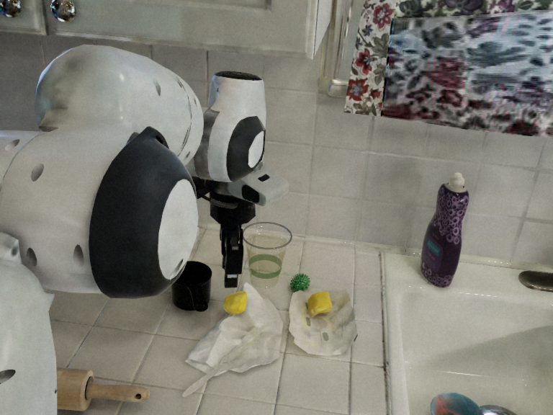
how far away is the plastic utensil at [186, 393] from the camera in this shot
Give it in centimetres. Approximately 87.2 centimetres
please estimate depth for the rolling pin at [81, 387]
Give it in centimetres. Approximately 80.5 centimetres
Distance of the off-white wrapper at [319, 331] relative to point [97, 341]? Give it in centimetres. Approximately 37.8 centimetres
